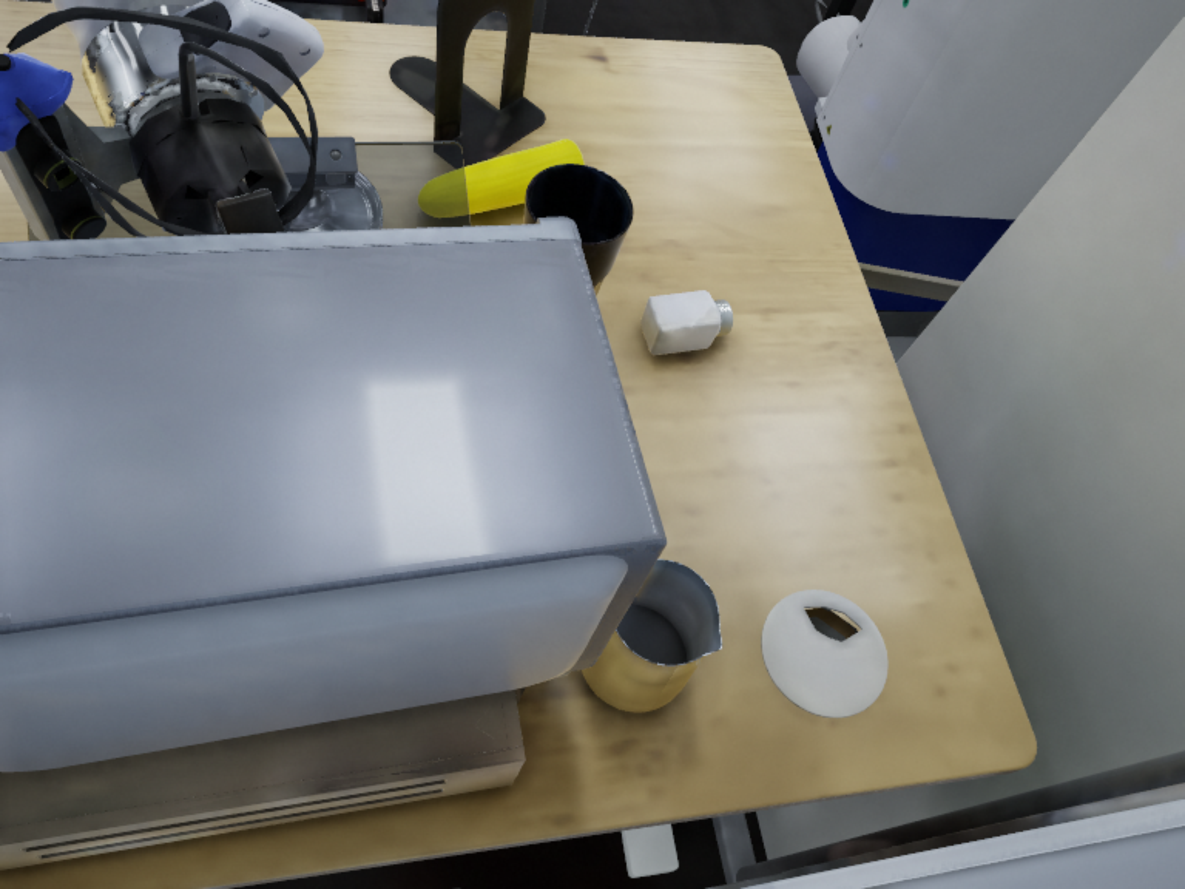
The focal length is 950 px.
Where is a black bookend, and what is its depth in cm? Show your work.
Position in the image: (488, 139)
Opposite edges: (399, 88), (526, 76)
Span in pixels = √((526 - 399)² + (88 - 76)²) = 128 px
Physical span ≈ 11.7 cm
Depth = focal length · physical span / span in pixels = 950 · 11.7 / 128 = 86.8 cm
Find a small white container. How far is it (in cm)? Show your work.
Position in the image: (695, 323)
Opposite edges: (641, 327), (720, 317)
Span in pixels = √((720 - 641)² + (327 - 317)²) = 80 px
Physical span ≈ 6.4 cm
Depth = focal length · physical span / span in pixels = 950 · 6.4 / 80 = 76.0 cm
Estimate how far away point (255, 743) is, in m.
0.51
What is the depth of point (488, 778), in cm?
55.0
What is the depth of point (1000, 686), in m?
0.68
